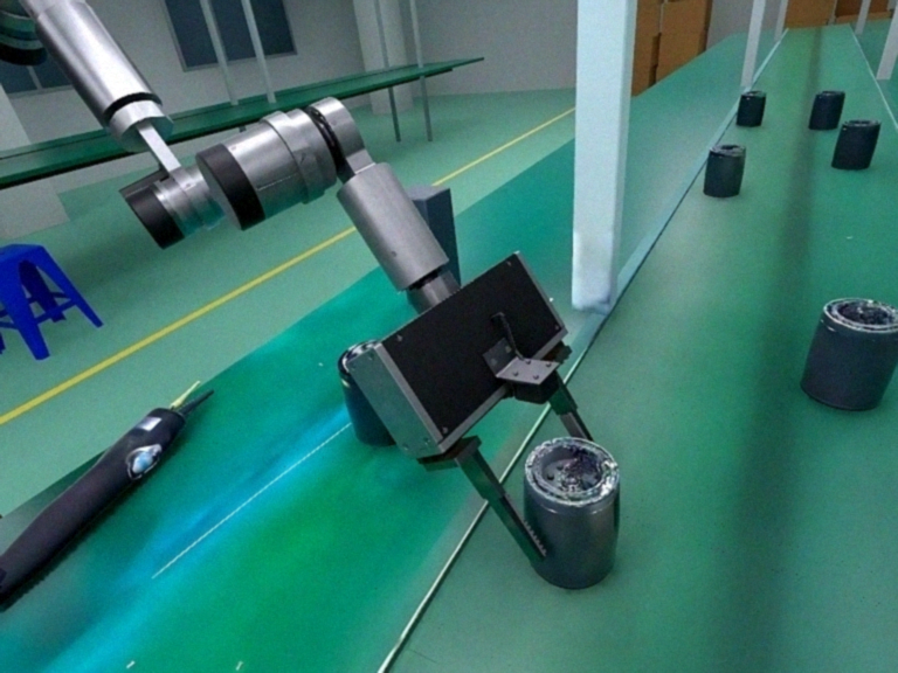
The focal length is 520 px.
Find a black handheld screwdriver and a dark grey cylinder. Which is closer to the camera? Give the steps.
Black handheld screwdriver: pixel (29, 560), depth ≈ 43.1 cm
Dark grey cylinder: pixel (582, 484), depth ≈ 36.1 cm
Depths: 36.1 < 43.1
Closer: dark grey cylinder
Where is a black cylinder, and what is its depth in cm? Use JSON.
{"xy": [754, 99], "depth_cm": 151.1}
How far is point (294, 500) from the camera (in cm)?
48.4
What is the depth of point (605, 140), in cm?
59.1
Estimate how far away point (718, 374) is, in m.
0.58
